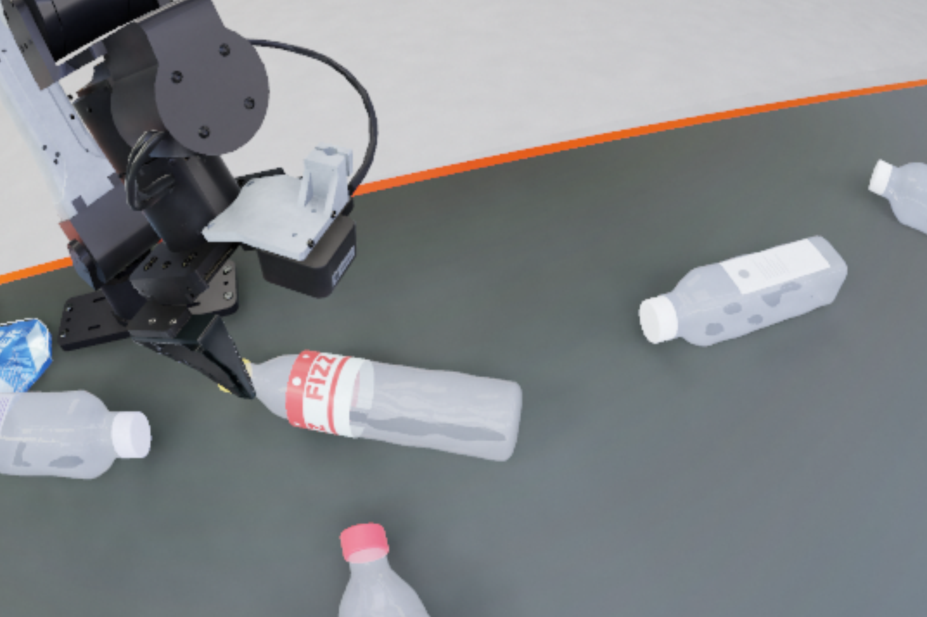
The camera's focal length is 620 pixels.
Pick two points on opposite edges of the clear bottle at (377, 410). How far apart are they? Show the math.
Physical size ≈ 5.7 cm
Endpoints: (373, 438), (385, 363)
Size in the image = √((385 - 373)² + (438 - 363)²) = 76 px
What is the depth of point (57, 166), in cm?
45.1
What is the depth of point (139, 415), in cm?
45.1
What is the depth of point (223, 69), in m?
0.251
